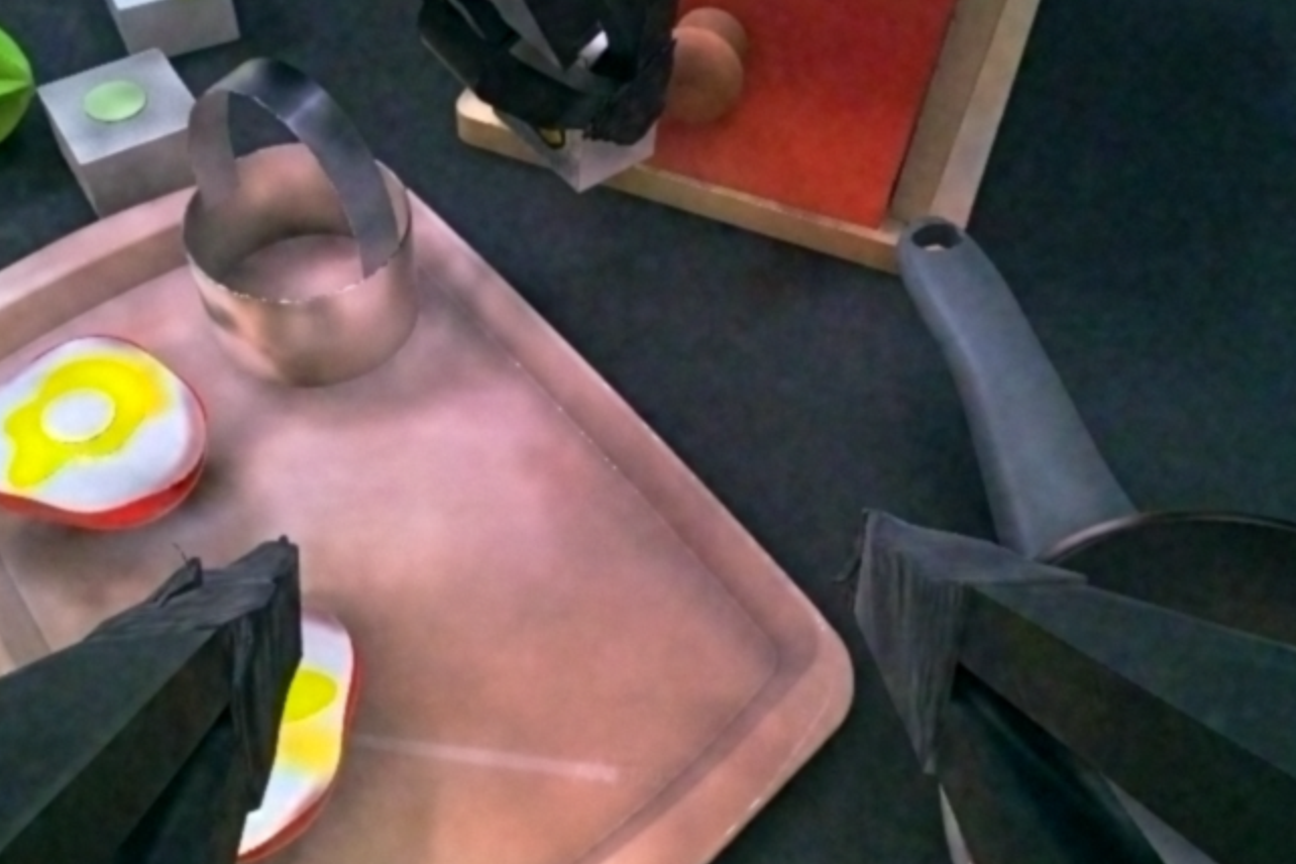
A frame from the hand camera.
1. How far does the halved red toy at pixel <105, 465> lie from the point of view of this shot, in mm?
257 mm.
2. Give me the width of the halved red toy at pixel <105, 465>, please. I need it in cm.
4.6 cm.
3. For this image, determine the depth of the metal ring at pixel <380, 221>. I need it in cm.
27.6 cm.
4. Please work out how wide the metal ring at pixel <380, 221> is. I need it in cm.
5.7 cm.
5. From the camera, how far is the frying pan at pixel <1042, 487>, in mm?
254 mm.
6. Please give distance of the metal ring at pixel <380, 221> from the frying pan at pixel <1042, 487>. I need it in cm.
15.7 cm.
